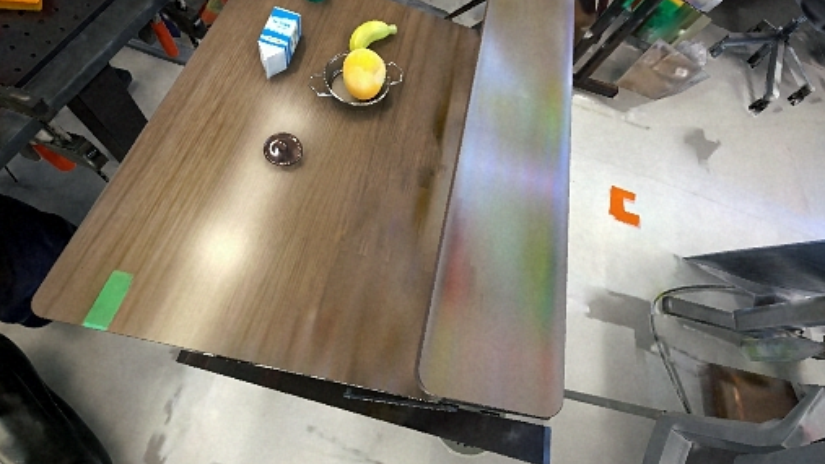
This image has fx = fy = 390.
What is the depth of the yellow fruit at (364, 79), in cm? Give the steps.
Real size ~ 6.9 cm
Edges: (364, 49), (364, 98)
Size in pixels = 98 - 49 = 49 px
Distance = focal length * real size / size in pixels = 390 * 6.9 / 49 = 54.9 cm
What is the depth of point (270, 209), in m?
0.496
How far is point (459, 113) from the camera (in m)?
0.634
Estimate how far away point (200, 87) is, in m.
0.547
